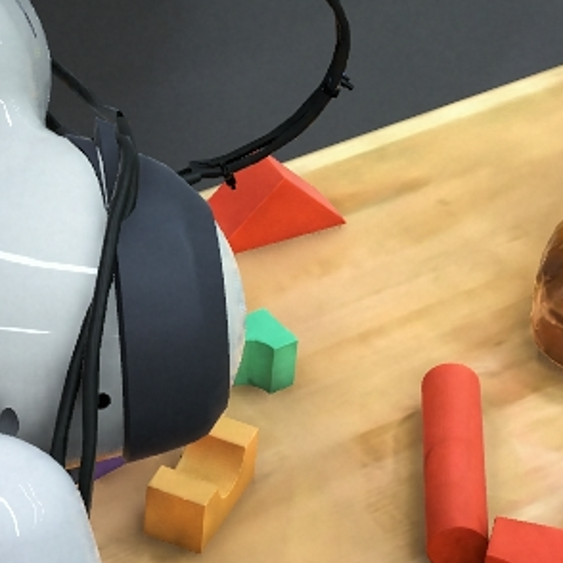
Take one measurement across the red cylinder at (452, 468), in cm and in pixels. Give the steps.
Real size ~ 3.6 cm
Edges: (423, 469), (484, 467)
Apparent size = sqrt((484 - 423)**2 + (469 - 467)**2) = 61 px
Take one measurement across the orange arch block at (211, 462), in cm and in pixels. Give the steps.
Real size ~ 8.6 cm
Edges: (160, 539), (240, 421)
Apparent size = sqrt((240 - 160)**2 + (539 - 421)**2) = 143 px
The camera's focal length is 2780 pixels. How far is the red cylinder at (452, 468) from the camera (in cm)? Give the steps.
Depth = focal length * real size / apparent size = 2780 * 3.6 / 61 = 164.1 cm
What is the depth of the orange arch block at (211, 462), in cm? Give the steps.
Depth = focal length * real size / apparent size = 2780 * 8.6 / 143 = 167.2 cm
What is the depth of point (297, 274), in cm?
182.1
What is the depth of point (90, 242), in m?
0.93
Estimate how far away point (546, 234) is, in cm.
189.5
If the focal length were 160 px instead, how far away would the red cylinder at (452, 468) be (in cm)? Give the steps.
Depth = focal length * real size / apparent size = 160 * 3.6 / 61 = 9.4 cm
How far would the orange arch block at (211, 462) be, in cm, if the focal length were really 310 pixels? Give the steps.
Depth = focal length * real size / apparent size = 310 * 8.6 / 143 = 18.6 cm
